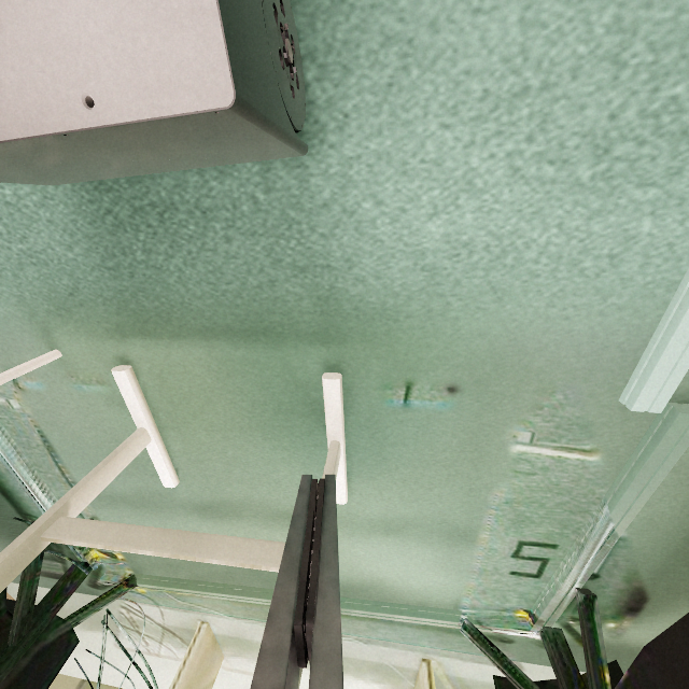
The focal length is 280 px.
<question>Checking: how far is the spot at pixel (158, 155) from my camera right now? Reply in plain English.</question>
<answer>I'd estimate 15.8 inches.</answer>
<question>the spot at pixel (6, 48) vs the spot at pixel (109, 146), which is further away
Reply in plain English.</question>
<answer>The spot at pixel (109, 146) is further away.</answer>
<question>Which is farther out, the spot at pixel (20, 98) or the spot at pixel (191, 544)? Reply in plain English.</question>
<answer>The spot at pixel (191, 544) is farther.</answer>
